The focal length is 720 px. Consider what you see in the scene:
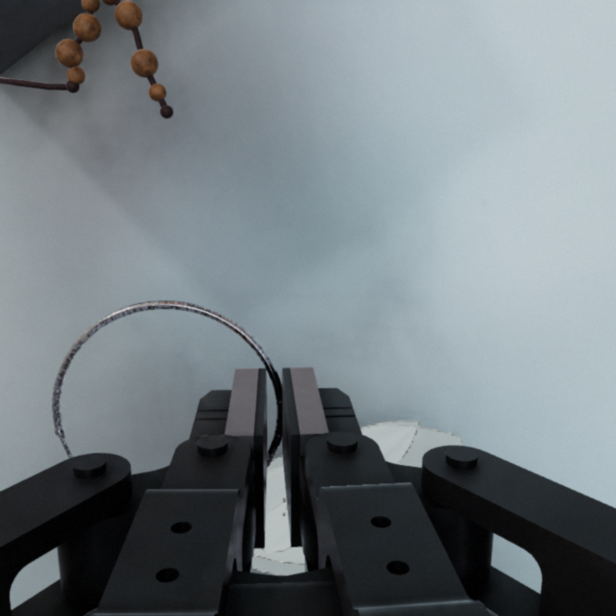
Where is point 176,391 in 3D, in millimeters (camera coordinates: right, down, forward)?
(-46, 29, 251)

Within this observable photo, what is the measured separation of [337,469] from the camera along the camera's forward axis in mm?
109

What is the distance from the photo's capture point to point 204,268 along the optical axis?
0.241 metres

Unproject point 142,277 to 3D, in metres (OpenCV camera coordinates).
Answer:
(-0.055, -0.010, 0.240)

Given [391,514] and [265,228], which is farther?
[265,228]

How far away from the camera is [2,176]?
0.750ft

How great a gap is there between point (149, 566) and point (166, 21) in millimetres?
185

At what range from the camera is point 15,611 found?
107 millimetres

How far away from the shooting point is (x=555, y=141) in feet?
0.773

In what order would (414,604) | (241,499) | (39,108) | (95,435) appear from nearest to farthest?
(414,604) < (241,499) < (39,108) < (95,435)

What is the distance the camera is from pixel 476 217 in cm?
24.1

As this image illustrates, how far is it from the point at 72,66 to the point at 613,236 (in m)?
0.180

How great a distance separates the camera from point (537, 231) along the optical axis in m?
0.243

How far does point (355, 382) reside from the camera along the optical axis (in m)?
0.254

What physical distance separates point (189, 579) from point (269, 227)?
172mm

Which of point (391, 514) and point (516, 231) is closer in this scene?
point (391, 514)

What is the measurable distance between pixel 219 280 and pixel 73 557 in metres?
0.144
